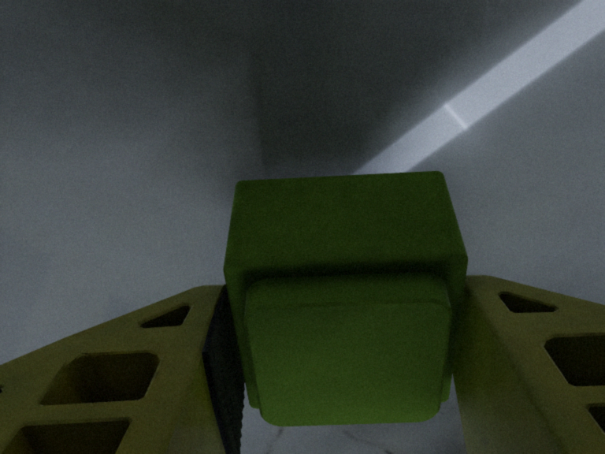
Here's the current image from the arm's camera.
### What's the length of the vector from the point at (490,16) to the point at (394,320) in m? Round it. Leave out the unit.
0.06

### Camera distance of the point at (394,320) in m? Round it. Leave out the unit.
0.08

### Measure the straight-line distance from the point at (117,308) to the point at (319,279). I need it in m. Round it. Leave out the unit.
0.08

### Depth of the point at (490,16) from the viewer in m? Round it. Leave out the unit.
0.10

### I want to know how far the point at (349,202) is from the point at (20,112). I need it in m. Round it. Leave out the unit.
0.06

### Could you estimate how far the point at (319,279) is from the camera in m? Round it. Leave out the unit.
0.08

### Figure out whether the point at (20,112) or the point at (117,308) is nearer the camera.
point at (20,112)

